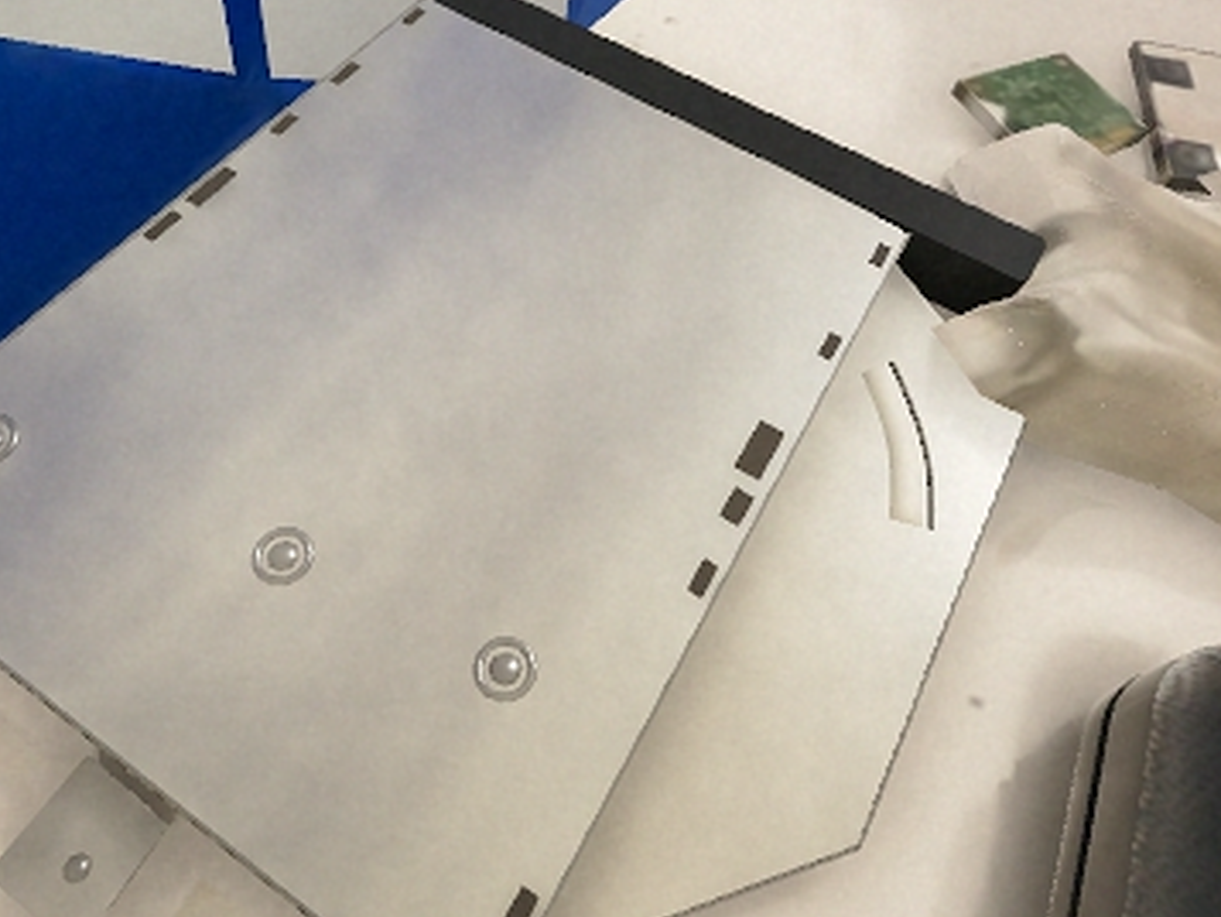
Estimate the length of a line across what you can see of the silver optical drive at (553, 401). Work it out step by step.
Physical size ~ 13.1 cm
Edge pixels: (203, 834), (782, 119)
Size in the image = sqrt((782 - 203)**2 + (834 - 119)**2) = 920 px
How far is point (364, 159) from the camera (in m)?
0.147
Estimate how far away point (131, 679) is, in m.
0.101
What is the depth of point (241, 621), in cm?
10.6
